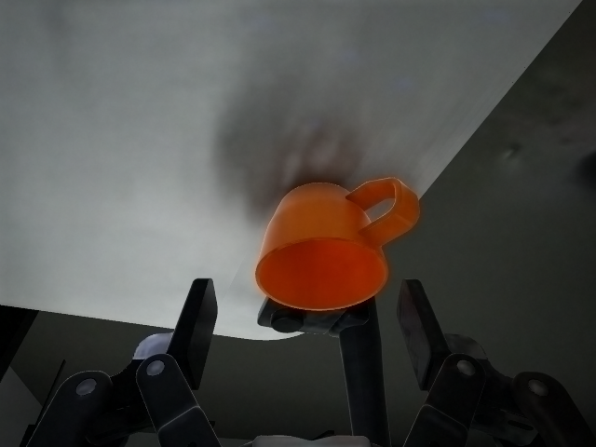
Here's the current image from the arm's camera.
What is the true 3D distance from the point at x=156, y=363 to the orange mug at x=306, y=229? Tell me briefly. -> Close to 66 mm.
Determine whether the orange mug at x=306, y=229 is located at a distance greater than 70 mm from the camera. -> yep
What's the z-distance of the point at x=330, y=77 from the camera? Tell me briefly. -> Its depth is about 123 mm.
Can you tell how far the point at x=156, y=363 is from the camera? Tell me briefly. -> 106 mm, roughly.
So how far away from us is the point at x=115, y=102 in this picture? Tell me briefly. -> That's 131 mm.
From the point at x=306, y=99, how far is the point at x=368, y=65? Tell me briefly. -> approx 24 mm
